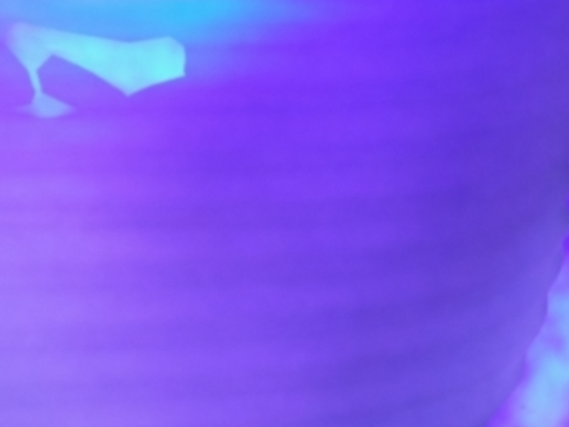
Query: Where along the depth axis is the spot at pixel (242, 146), counting from the camera?
(1) 0.52 metres (2) 0.31 metres
Result: 2
Query: Please tell me the depth of the spot at pixel (17, 260) as seen from the camera.
(1) 0.46 metres (2) 0.31 metres
Result: 2
Query: Estimate depth: the spot at pixel (137, 330).
(1) 0.07 metres (2) 0.15 metres (3) 0.32 metres
Result: 3
Query: From this vantage point, how far off is the spot at pixel (325, 310)?
(1) 0.33 metres (2) 0.09 metres (3) 0.64 metres (4) 0.17 metres
Result: 1
Query: The spot at pixel (336, 315) — depth?
(1) 0.33 metres (2) 0.19 metres
Result: 1
Query: What depth would a depth sensor at the camera report for the spot at pixel (481, 231)?
(1) 0.34 metres (2) 0.69 metres
Result: 1
